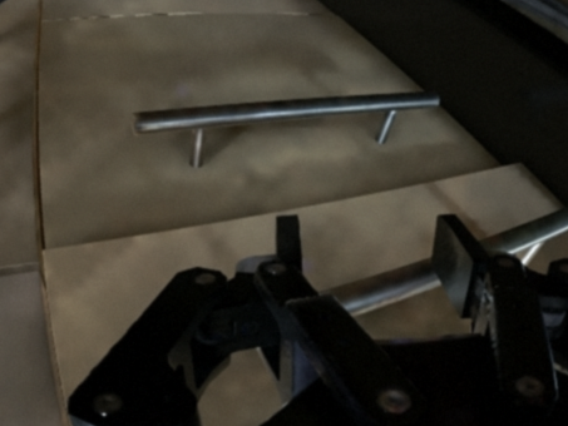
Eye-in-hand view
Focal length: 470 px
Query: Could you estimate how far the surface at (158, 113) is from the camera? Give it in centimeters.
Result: 23.2 cm or so.
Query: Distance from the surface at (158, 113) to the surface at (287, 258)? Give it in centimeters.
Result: Roughly 13.4 cm in a straight line.
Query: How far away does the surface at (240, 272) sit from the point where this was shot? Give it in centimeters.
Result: It's roughly 13.3 cm from the lens.
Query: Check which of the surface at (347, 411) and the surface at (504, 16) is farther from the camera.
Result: The surface at (504, 16), I'd say.
